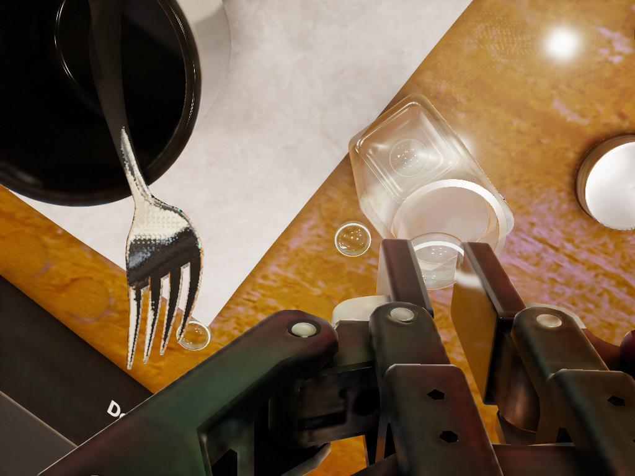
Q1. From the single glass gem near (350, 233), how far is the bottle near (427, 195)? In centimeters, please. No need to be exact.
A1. 4 cm.

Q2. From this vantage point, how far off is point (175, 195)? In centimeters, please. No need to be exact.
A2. 32 cm.

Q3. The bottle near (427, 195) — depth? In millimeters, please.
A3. 313 mm.

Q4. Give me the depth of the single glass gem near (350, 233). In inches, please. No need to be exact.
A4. 13 in.

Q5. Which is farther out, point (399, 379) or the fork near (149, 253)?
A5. The fork near (149, 253).

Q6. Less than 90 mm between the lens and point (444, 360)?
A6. Nope.

